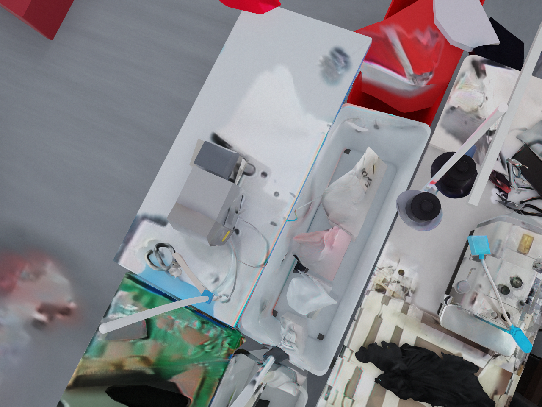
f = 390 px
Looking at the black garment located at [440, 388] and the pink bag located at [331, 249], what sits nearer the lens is the black garment.
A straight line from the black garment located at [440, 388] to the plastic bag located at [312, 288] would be 1.7 feet long.
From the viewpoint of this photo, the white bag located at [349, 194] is 4.8 feet away.
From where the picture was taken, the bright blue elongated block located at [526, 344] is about 3.4 feet away.
